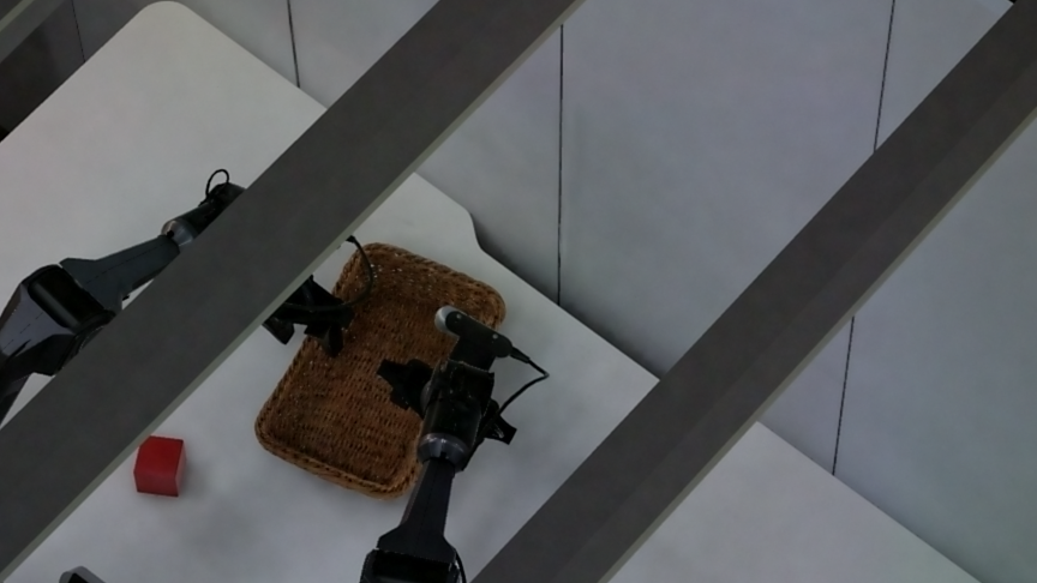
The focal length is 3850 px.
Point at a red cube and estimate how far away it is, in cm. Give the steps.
Position in the image: (154, 458)
Opposite edges: (156, 494), (164, 436)
Span in pixels = √((164 - 156)² + (494 - 436)²) = 59 px
Physical span ≈ 6.7 cm
Depth = focal length · physical span / span in pixels = 3850 · 6.7 / 59 = 437.2 cm
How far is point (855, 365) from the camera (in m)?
4.084
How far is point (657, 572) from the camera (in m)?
4.261
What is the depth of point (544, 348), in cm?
440.6
